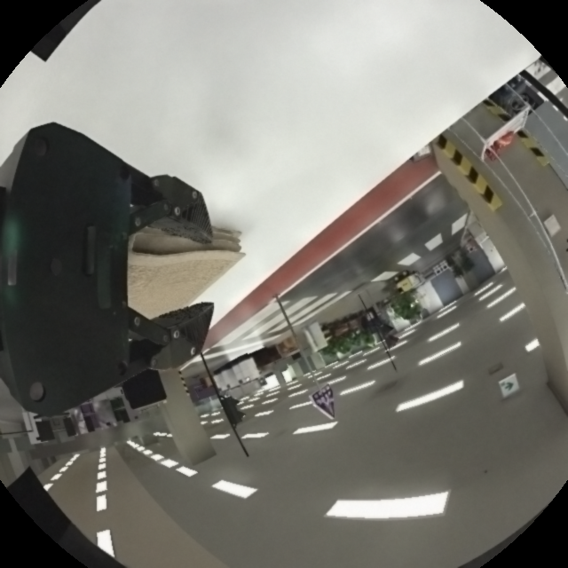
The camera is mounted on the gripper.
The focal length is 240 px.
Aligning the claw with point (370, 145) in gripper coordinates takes 167mm to the right and 170mm up.
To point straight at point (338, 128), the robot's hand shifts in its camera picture up.
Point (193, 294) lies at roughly 357mm from the camera.
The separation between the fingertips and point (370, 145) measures 254mm.
